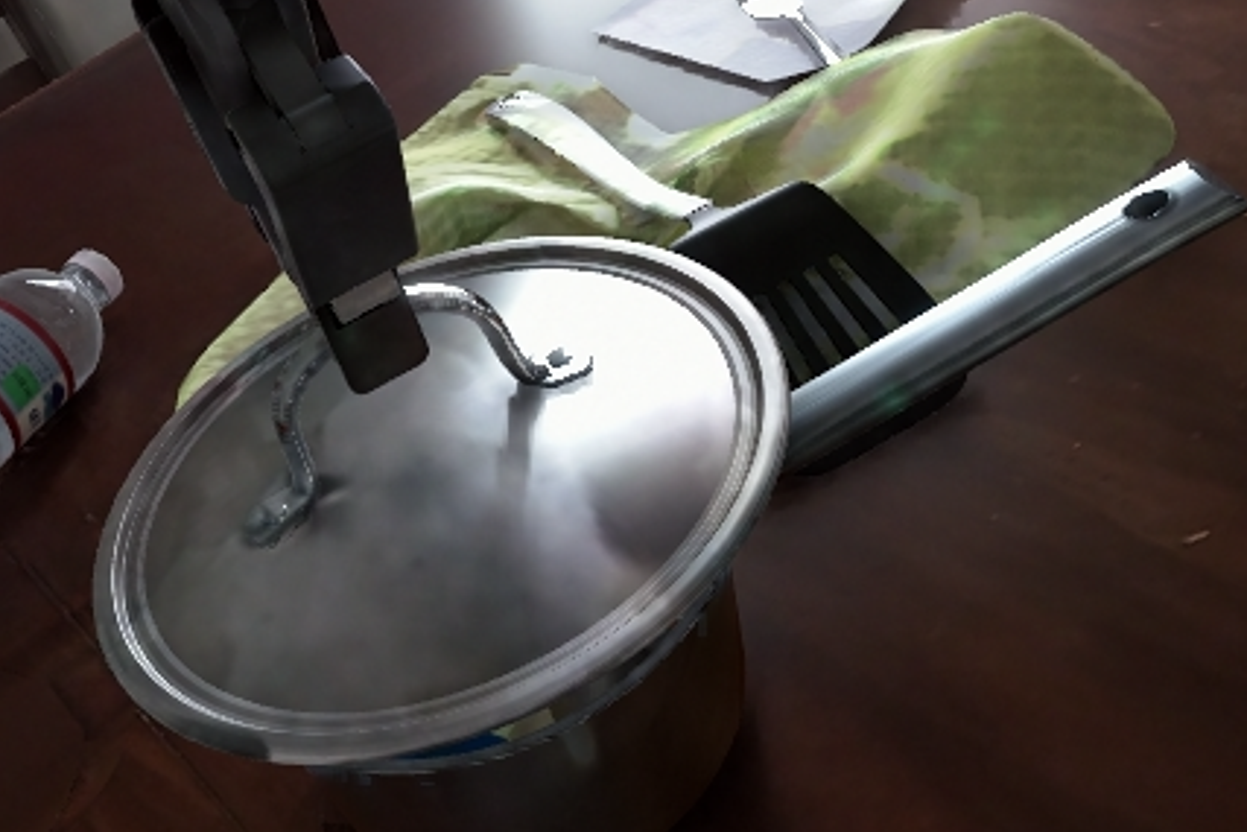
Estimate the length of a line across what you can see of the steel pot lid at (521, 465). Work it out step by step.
Physical size ≈ 18.6 cm
Edge pixels: (105, 655), (779, 348)
Size in the image = √((779 − 105)² + (655 − 348)²) = 741 px
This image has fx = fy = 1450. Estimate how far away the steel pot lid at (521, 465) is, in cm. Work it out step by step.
Distance = focal length × physical size / size in the image = 1450 × 18.6 / 741 = 36.4 cm
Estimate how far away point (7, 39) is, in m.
1.561
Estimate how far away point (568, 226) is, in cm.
60.4
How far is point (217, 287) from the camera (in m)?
0.717
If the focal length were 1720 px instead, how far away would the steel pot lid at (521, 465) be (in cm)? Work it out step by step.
Distance = focal length × physical size / size in the image = 1720 × 18.6 / 741 = 43.2 cm
